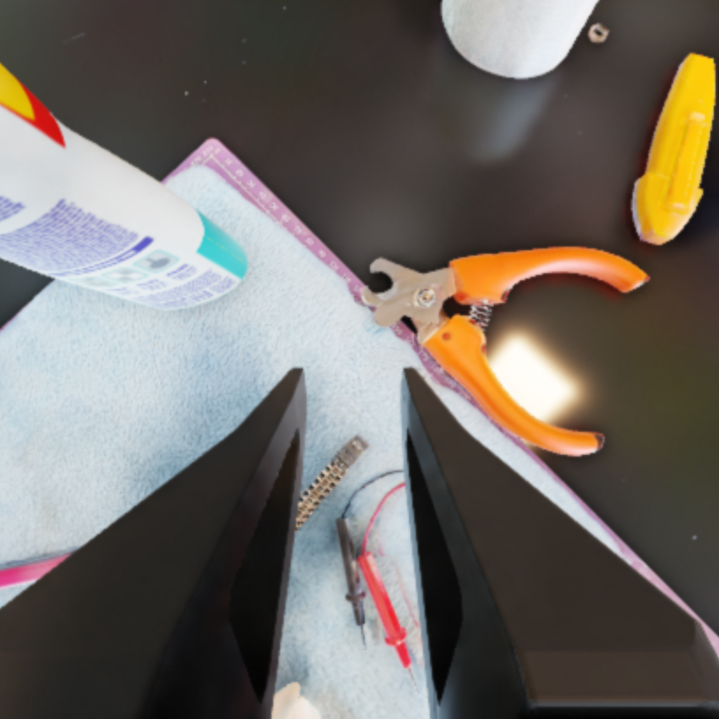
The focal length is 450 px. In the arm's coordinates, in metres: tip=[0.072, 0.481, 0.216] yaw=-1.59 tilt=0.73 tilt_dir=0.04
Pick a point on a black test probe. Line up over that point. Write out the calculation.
Black test probe: at (353, 584)
Spot straight below the gripper: (371, 377)
Error right in the picture ≈ -0.008 m
Error up in the picture ≈ -0.098 m
Picture right, in the arm's axes = (cos(yaw), sin(yaw)) = (cos(-1.59), sin(-1.59)) = (-0.019, -1.000)
Picture up, in the arm's axes = (-sin(yaw), cos(yaw)) = (1.000, -0.019)
Move = error right * picture right + error up * picture up = -0.008 * (-0.019, -1.000) + (-0.098) * (1.000, -0.019) = (-0.098, 0.010) m
Target = tip + move = (0.072, 0.481) + (-0.098, 0.010) = (-0.026, 0.491) m
Distance to move = sqrt((-0.098)^2 + 0.010^2) = 0.099 m
Lined up before moving (within 0.02 m)? 0.099 >= 0.02, so no
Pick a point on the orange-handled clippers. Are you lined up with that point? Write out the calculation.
Orange-handled clippers: at (471, 275)
Spot straight below the gripper: (371, 377)
Error right in the picture ≈ 0.054 m
Error up in the picture ≈ 0.053 m
Picture right, in the arm's axes = (cos(yaw), sin(yaw)) = (cos(-1.59), sin(-1.59)) = (-0.019, -1.000)
Picture up, in the arm's axes = (-sin(yaw), cos(yaw)) = (1.000, -0.019)
Move = error right * picture right + error up * picture up = 0.054 * (-0.019, -1.000) + 0.053 * (1.000, -0.019) = (0.052, -0.055) m
Target = tip + move = (0.072, 0.481) + (0.052, -0.055) = (0.124, 0.426) m
Distance to move = sqrt(0.052^2 + (-0.055)^2) = 0.076 m
Lined up (within 0.02 m)? 0.076 >= 0.02, so no
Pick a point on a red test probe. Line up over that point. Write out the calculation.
Red test probe: at (381, 598)
Spot straight below the gripper: (371, 377)
Error right in the picture ≈ 0.005 m
Error up in the picture ≈ -0.104 m
Picture right, in the arm's axes = (cos(yaw), sin(yaw)) = (cos(-1.59), sin(-1.59)) = (-0.019, -1.000)
Picture up, in the arm's axes = (-sin(yaw), cos(yaw)) = (1.000, -0.019)
Move = error right * picture right + error up * picture up = 0.005 * (-0.019, -1.000) + (-0.104) * (1.000, -0.019) = (-0.104, -0.003) m
Target = tip + move = (0.072, 0.481) + (-0.104, -0.003) = (-0.032, 0.478) m
Distance to move = sqrt((-0.104)^2 + (-0.003)^2) = 0.104 m
Lined up before moving (within 0.02 m)? 0.104 >= 0.02, so no
